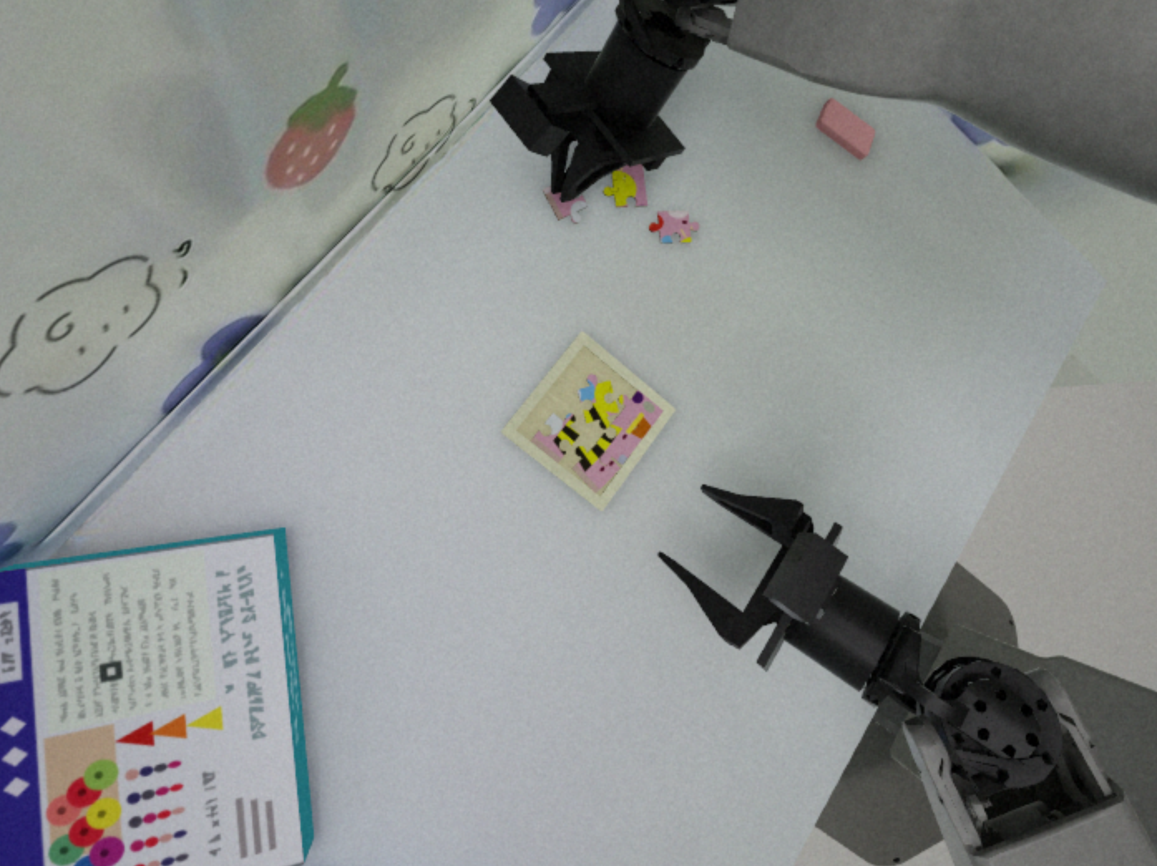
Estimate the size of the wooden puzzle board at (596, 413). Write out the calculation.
True size: about 10.7 cm
Edge pixels: (551, 471), (630, 371)
Apparent size = sqrt((630 - 551)^2 + (471 - 371)^2) = 127 px
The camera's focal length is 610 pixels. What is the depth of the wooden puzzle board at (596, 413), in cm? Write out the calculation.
Distance from the camera = focal length * true size / apparent size = 610 * 10.7 / 127 = 51.4 cm
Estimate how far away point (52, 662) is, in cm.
37.7
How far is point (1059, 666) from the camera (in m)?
0.58
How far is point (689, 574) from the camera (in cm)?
41.9
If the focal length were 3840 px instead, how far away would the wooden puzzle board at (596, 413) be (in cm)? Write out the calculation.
Distance from the camera = focal length * true size / apparent size = 3840 * 10.7 / 127 = 323.5 cm
